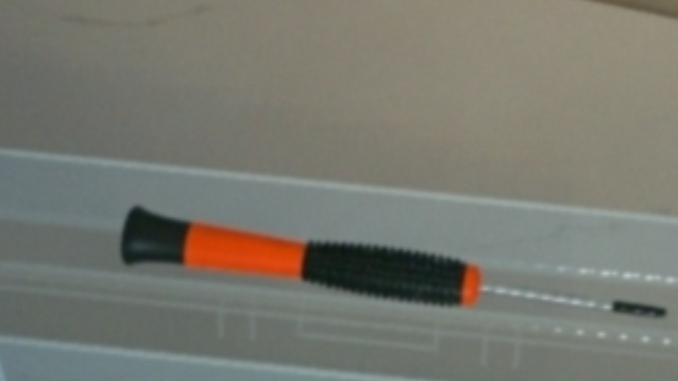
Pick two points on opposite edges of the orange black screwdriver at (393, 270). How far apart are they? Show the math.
Actual size ~ 14.3 cm
Edges: (122, 233), (657, 306)
Apparent size = sqrt((657 - 122)**2 + (306 - 233)**2) = 540 px
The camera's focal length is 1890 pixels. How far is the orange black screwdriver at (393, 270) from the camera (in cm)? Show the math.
Depth = focal length * actual size / apparent size = 1890 * 14.3 / 540 = 50.0 cm
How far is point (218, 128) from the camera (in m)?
0.705
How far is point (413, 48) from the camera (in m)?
0.740
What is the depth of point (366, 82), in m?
0.725
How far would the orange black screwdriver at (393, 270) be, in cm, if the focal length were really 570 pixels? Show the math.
Depth = focal length * actual size / apparent size = 570 * 14.3 / 540 = 15.1 cm
